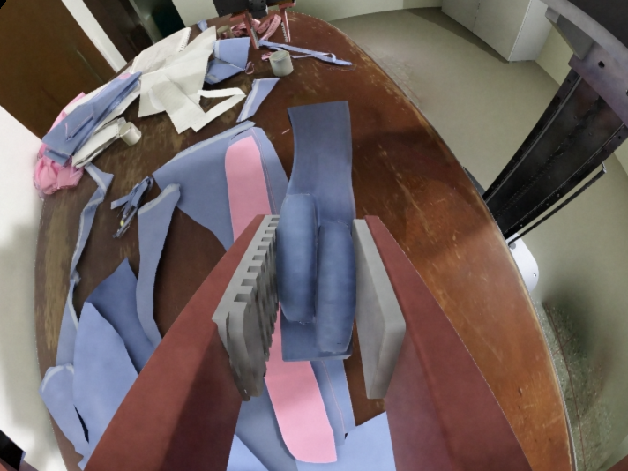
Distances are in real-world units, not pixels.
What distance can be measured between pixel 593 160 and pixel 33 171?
4.298 feet

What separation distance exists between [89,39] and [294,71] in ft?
4.476

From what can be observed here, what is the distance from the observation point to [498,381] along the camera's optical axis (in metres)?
0.239

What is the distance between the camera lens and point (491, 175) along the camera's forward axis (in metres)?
1.176

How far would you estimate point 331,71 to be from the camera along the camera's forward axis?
17.54 inches

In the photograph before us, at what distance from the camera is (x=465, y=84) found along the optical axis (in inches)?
55.97

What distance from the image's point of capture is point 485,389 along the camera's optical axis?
0.070 ft

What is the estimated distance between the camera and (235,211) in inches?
14.16

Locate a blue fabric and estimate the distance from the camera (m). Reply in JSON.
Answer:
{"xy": [334, 391], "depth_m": 0.268}

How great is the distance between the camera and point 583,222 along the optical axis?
39.31 inches

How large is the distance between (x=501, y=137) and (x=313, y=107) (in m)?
1.690

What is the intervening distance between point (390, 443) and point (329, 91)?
52.4cm

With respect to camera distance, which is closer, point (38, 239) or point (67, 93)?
point (38, 239)

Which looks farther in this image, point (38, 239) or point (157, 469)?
point (38, 239)

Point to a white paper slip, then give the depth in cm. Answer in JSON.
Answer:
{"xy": [175, 100], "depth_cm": 46.2}

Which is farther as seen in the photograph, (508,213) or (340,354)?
(508,213)

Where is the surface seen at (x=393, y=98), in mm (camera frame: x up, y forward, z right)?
(230, 401, 133)

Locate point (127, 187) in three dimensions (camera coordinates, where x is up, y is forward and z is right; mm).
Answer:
(92, 424, -353)

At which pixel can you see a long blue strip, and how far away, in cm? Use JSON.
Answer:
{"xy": [323, 288], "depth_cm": 6.0}

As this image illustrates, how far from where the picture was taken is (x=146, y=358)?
0.295 metres
